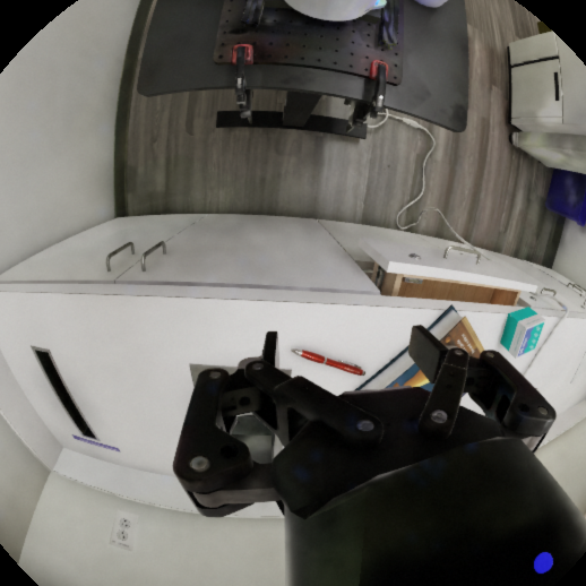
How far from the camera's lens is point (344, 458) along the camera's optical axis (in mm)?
63

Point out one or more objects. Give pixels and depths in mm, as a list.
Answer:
- blue recycling bin (567, 204): 929 mm
- red pen (295, 351): 370 mm

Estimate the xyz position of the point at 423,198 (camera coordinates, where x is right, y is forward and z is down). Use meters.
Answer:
(0.645, 1.130, -0.479)

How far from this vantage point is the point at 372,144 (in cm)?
101.3

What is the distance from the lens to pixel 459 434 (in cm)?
6.4

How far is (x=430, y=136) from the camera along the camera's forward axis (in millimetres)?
985

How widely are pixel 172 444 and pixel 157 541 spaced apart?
1.032 feet

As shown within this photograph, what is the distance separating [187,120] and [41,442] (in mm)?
1325

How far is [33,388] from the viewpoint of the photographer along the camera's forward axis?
399 mm

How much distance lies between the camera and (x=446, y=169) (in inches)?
41.83

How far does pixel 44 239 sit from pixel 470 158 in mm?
1853

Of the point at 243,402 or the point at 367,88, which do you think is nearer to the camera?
the point at 243,402

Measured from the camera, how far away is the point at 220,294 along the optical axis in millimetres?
349

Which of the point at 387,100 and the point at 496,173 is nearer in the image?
the point at 387,100

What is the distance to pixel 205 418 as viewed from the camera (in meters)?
0.078

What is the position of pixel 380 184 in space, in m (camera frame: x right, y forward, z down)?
(0.404, 1.097, -0.507)

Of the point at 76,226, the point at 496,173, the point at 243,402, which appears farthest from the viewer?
the point at 496,173

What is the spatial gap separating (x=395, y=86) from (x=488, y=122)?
124.2cm
